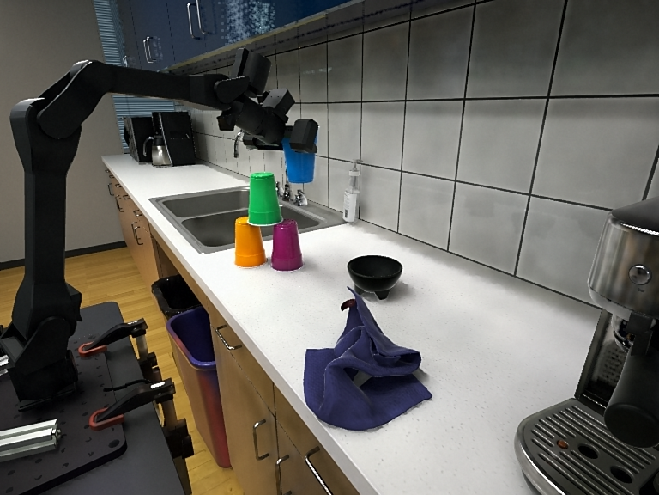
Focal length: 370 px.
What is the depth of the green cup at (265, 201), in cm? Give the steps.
Actual span ≈ 13.0 cm
Edges: (265, 172), (265, 226)
Span in pixels = 226 - 172 = 54 px
Depth = focal length × actual span / span in pixels = 370 × 13.0 / 54 = 89.1 cm
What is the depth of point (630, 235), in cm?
31.1
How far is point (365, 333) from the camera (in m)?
0.583
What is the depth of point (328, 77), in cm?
134.8
